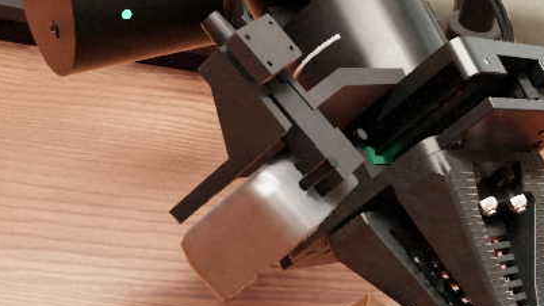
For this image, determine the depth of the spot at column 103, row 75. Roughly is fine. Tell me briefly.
Maybe 28 inches.
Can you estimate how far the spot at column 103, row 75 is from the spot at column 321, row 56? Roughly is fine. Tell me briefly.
They're about 15 inches apart.
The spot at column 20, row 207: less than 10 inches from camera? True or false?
false
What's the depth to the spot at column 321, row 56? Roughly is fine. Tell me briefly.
14 inches or so.
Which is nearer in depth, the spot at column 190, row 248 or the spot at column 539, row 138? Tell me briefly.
Going with the spot at column 190, row 248.
